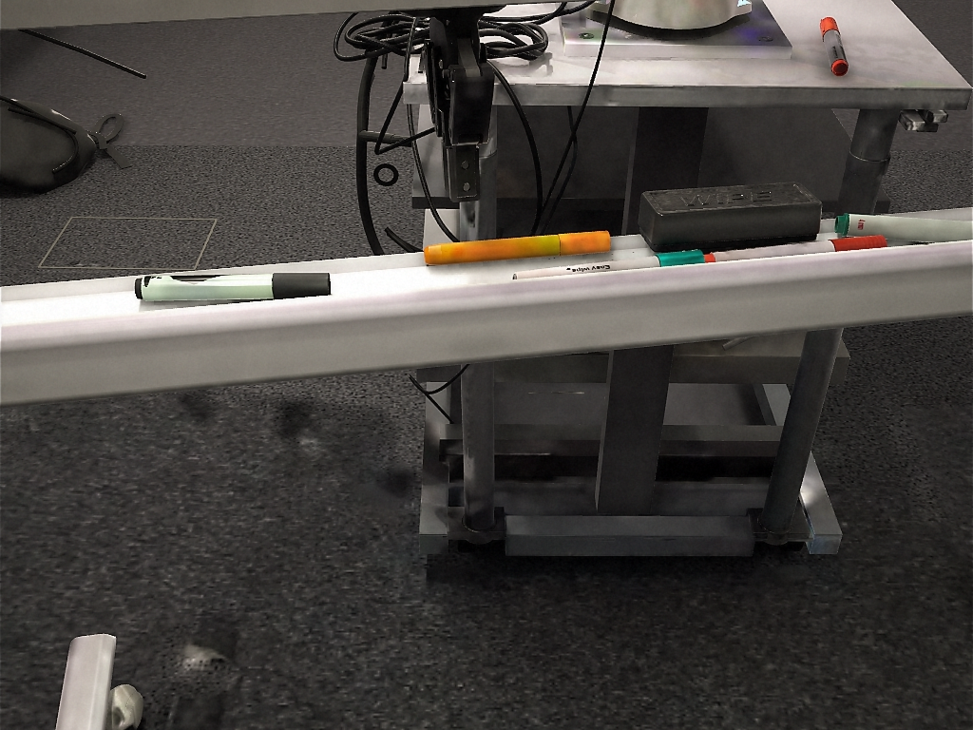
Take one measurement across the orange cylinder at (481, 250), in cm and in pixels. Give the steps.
Real size ≈ 10.1 cm
Edges: (423, 255), (560, 245)
Apparent size = √((560 - 423)² + (255 - 245)²) = 137 px
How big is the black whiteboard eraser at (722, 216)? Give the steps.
Real size ≈ 13.3 cm
Edges: (637, 223), (821, 209)
Apparent size = √((821 - 637)² + (223 - 209)²) = 185 px
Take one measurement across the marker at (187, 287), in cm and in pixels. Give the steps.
Real size ≈ 9.4 cm
Edges: (135, 288), (271, 286)
Apparent size = √((271 - 135)² + (288 - 286)²) = 136 px
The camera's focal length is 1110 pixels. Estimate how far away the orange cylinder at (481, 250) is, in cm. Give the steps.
Depth = focal length · real size / apparent size = 1110 · 10.1 / 137 = 81.8 cm
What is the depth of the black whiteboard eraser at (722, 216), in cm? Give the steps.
Depth = focal length · real size / apparent size = 1110 · 13.3 / 185 = 79.8 cm
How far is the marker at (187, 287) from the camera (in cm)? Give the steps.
Depth = focal length · real size / apparent size = 1110 · 9.4 / 136 = 76.7 cm
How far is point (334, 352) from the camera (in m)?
0.745
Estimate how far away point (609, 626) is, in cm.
153.7
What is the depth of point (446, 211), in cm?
181.1
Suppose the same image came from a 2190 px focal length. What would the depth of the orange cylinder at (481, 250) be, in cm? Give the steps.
Depth = focal length · real size / apparent size = 2190 · 10.1 / 137 = 161.5 cm
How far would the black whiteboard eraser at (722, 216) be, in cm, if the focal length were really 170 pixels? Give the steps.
Depth = focal length · real size / apparent size = 170 · 13.3 / 185 = 12.2 cm
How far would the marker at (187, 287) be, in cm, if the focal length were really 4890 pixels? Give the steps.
Depth = focal length · real size / apparent size = 4890 · 9.4 / 136 = 338.0 cm
